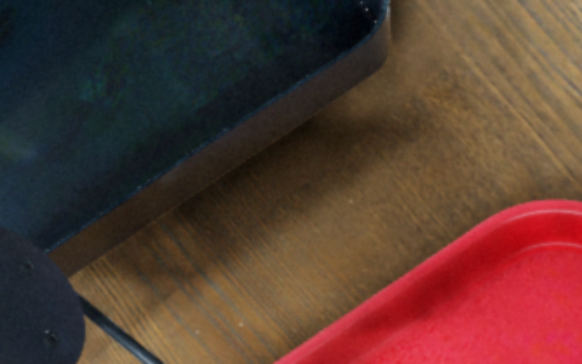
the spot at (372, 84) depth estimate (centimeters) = 92.2
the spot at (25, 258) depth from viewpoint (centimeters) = 64.1
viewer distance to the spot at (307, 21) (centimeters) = 92.8
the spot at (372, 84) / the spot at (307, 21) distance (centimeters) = 4.0
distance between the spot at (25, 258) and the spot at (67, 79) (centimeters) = 31.5
